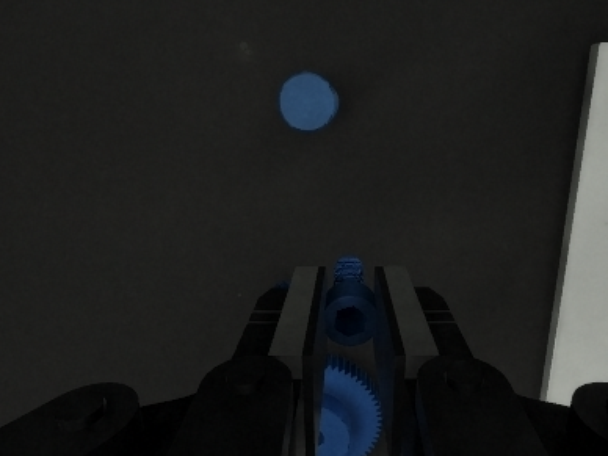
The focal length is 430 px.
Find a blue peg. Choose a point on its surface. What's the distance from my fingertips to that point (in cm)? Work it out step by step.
Where the fingertips would meet: pixel (350, 319), depth ≈ 9.5 cm
Blue peg: pixel (312, 104), depth ≈ 11.9 cm
Forward = object depth − fingertip depth = 11.9 − 9.5 = 2.4 cm
Right of the fingertips ≈ -1.0 cm
Down from the fingertips ≈ -5.5 cm
Distance = √(forward² + right² + down²) = √(2.4² + (-1.0)² + (-5.5)²) = 6.1 cm
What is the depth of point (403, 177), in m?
0.175
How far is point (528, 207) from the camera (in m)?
0.178
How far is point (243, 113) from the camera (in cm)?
16.8
